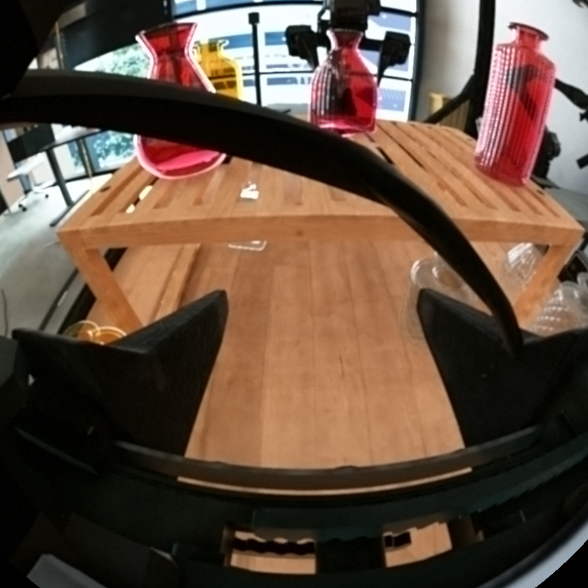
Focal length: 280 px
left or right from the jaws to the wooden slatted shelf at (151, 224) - Left
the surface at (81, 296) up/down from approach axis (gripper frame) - Down by 3.8 inches
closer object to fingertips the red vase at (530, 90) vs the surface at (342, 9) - The red vase at (530, 90)
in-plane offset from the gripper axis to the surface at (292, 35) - Left by 1.0 inches and up by 9.9 inches
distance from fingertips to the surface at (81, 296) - 13.7 inches
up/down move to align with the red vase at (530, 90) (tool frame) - Up by 5.0 inches
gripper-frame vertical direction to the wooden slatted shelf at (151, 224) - Up
